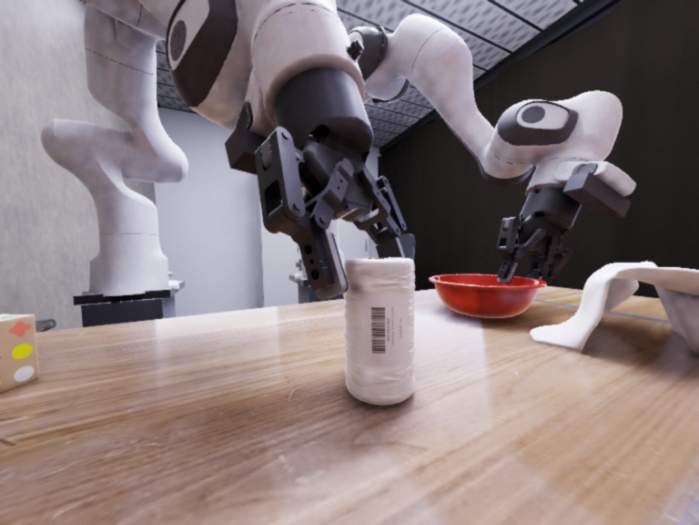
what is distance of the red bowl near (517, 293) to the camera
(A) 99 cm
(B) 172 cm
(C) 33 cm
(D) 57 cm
(C)
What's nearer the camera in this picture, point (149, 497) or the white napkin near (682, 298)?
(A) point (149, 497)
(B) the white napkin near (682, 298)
(A)
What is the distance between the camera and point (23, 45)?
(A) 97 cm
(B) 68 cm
(A)
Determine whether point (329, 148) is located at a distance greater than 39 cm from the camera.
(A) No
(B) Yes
(A)
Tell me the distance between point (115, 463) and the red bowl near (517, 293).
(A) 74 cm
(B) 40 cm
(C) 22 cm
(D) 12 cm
(B)
